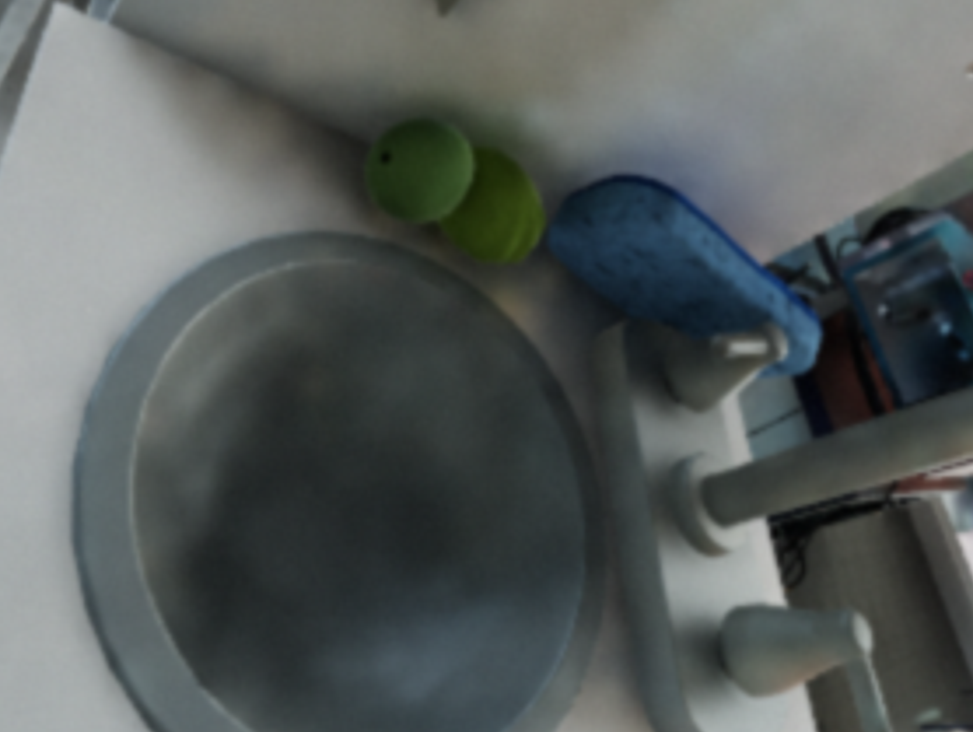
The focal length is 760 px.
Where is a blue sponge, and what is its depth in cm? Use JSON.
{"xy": [649, 218], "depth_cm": 26.6}
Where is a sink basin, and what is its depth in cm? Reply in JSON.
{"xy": [362, 583], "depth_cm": 26.4}
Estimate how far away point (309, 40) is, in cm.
23.2
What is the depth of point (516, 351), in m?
0.273
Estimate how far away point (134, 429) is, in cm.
17.5
